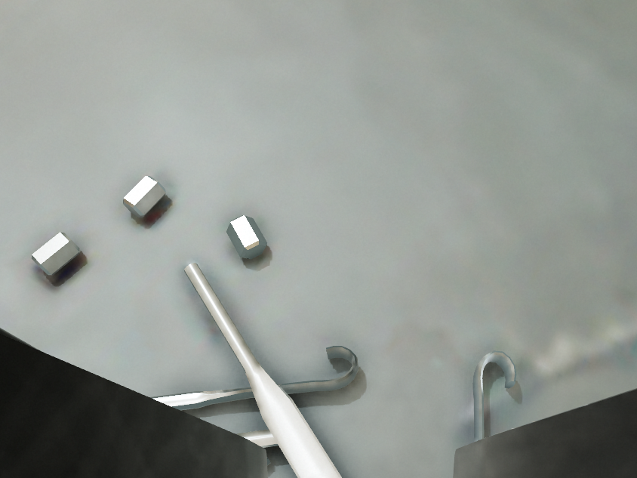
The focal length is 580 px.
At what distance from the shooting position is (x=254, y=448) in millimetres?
71

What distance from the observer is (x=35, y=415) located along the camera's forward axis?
25 millimetres

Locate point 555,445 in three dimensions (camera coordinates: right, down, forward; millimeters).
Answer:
(18, 16, 45)

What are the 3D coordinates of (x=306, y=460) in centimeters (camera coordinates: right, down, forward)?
(-0.4, 6.5, 17.4)

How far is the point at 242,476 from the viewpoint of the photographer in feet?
0.21

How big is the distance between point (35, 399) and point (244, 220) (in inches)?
7.54

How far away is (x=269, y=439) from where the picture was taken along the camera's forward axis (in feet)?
0.59

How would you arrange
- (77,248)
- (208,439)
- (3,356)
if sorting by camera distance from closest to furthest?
(3,356), (208,439), (77,248)

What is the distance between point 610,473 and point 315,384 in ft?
0.51

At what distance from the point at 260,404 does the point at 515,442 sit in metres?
0.14

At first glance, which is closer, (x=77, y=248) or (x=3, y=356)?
(x=3, y=356)

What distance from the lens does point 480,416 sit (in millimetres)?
180

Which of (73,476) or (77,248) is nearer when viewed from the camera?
(73,476)

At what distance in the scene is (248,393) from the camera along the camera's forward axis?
18.9 cm

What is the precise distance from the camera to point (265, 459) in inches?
3.17

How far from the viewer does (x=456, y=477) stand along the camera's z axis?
7.9cm
